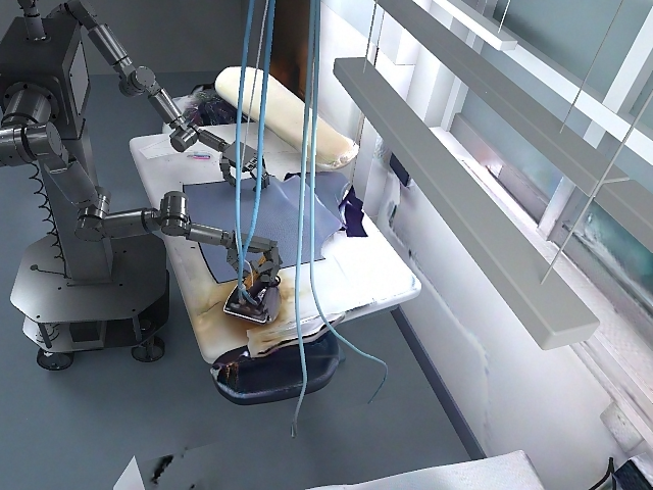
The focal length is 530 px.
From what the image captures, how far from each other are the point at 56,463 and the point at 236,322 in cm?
98.2

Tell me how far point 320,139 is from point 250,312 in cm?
86.4

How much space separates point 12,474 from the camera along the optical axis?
1.88 m

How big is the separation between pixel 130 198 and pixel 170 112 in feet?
4.28

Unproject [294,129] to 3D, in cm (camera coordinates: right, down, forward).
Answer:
(-13.1, -47.1, 214.6)

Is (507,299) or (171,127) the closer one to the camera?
(507,299)

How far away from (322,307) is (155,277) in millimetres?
811

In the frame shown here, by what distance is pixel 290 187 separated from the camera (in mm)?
2030

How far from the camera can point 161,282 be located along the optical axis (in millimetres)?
2089

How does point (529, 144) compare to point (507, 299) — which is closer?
point (507, 299)

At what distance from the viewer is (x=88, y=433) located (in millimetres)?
2024

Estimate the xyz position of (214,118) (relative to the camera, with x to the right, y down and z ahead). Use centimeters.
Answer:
(-51.5, -58.1, 243.5)

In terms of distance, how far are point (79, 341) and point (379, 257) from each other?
1173mm

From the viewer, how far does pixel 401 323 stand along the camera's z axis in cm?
256.9

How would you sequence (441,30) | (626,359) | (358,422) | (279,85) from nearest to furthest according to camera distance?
1. (441,30)
2. (626,359)
3. (358,422)
4. (279,85)

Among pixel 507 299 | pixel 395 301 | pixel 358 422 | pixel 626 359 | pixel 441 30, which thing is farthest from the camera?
pixel 358 422

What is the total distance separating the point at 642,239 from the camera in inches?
25.81

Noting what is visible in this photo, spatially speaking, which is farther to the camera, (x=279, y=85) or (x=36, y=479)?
(x=279, y=85)

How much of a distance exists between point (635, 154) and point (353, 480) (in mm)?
1481

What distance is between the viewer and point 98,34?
1.81 m

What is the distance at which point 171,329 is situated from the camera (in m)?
2.43

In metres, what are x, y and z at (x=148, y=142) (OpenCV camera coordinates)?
(-0.742, -0.427, 2.199)

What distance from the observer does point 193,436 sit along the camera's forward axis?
2.07 metres
